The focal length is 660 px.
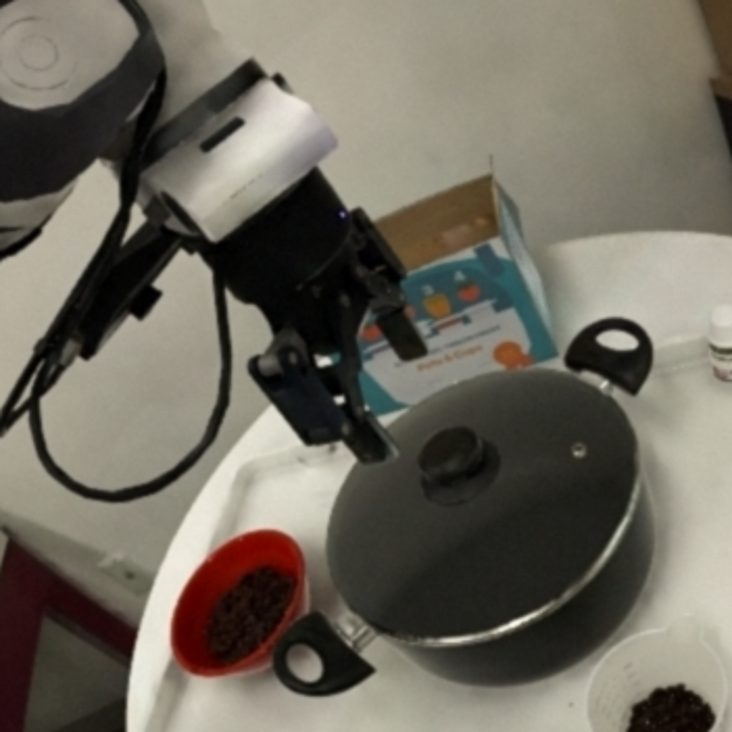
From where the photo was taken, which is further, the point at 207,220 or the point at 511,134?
the point at 511,134

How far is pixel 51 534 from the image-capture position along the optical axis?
126.0 cm

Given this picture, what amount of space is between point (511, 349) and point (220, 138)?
506mm

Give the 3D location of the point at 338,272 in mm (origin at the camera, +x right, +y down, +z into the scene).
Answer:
(-14, -51, 355)

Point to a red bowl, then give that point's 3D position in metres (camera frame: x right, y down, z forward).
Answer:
[220, 576], at (-0.153, 0.218, 0.649)

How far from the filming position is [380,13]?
917mm

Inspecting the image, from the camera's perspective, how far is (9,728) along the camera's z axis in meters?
0.892

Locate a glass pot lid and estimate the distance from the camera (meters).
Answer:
[399,555], 0.428 meters

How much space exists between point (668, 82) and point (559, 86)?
22.2 cm

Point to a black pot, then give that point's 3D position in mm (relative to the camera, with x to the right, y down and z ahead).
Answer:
(511, 664), at (96, 190, 386)

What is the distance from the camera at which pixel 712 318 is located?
0.516 m

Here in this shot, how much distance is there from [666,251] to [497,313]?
0.253m

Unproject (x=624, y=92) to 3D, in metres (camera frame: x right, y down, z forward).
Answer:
(0.450, -0.494, 1.039)

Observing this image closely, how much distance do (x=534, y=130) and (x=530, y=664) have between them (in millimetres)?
910

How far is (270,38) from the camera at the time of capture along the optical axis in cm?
90.7

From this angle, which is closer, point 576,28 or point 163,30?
point 163,30

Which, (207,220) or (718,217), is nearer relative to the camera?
(207,220)

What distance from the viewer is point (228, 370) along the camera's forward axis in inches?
10.63

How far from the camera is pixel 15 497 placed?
119.7cm

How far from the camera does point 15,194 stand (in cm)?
19.2
